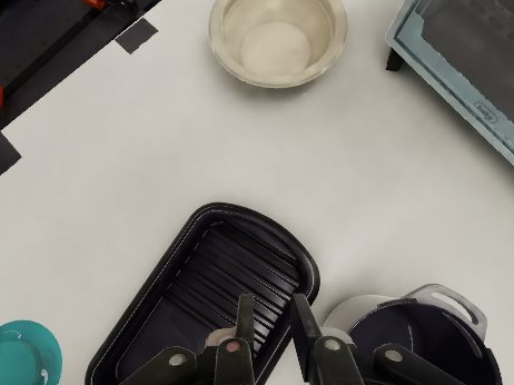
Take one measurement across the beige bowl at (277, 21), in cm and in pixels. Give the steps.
Physical size ≈ 15.8 cm
Edge pixels: (208, 27), (347, 27)
Size in pixels = 347 - 208 = 139 px
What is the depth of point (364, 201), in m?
0.288
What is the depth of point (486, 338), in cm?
26.2
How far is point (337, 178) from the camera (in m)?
0.294
